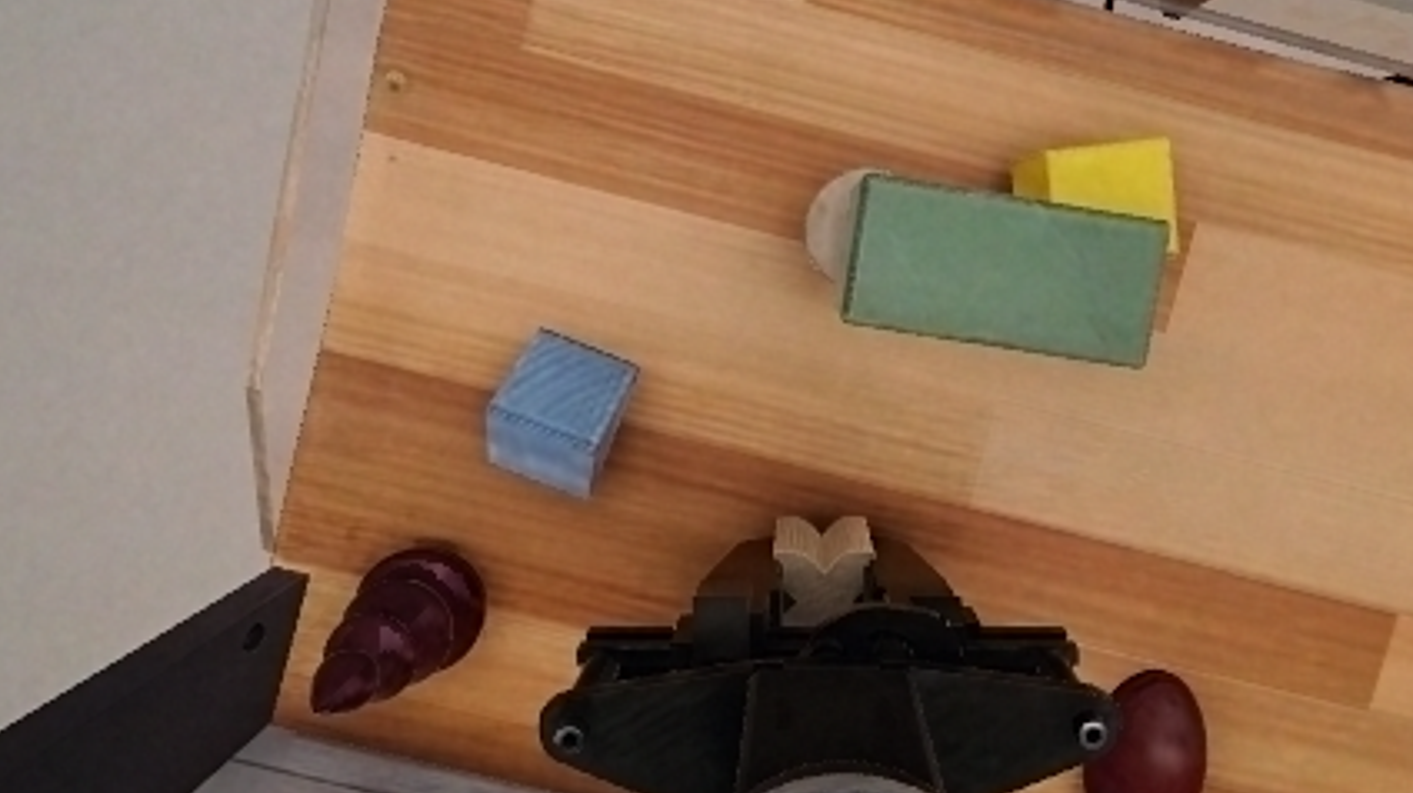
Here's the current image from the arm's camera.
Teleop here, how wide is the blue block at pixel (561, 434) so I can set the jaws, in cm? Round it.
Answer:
3 centimetres wide.
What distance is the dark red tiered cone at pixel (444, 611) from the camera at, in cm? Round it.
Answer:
Roughly 19 centimetres.
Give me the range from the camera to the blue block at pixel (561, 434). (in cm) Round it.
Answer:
I'd estimate 19 centimetres.
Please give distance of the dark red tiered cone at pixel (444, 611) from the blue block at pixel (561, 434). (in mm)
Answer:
roughly 54 millimetres
